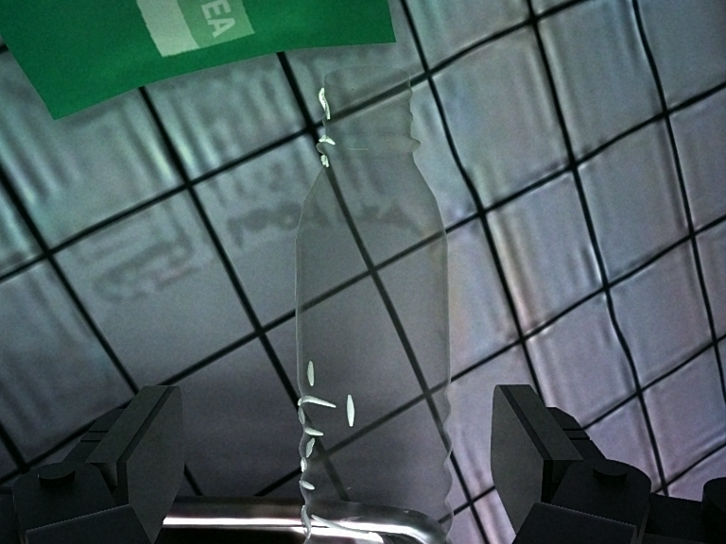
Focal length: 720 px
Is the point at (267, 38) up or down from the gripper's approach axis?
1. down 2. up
2. up
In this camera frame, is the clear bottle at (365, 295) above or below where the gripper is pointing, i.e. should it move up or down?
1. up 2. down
1. up
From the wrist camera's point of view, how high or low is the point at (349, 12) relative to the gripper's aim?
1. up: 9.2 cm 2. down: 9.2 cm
1. up: 9.2 cm
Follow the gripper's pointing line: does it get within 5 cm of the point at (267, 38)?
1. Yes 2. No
2. No
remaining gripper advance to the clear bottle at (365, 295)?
2.5 cm
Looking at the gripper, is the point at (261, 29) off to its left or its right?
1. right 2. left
2. left
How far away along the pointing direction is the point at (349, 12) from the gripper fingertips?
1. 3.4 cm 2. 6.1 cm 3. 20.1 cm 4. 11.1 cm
2. 6.1 cm
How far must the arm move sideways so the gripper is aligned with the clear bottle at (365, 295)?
right: 0.6 cm
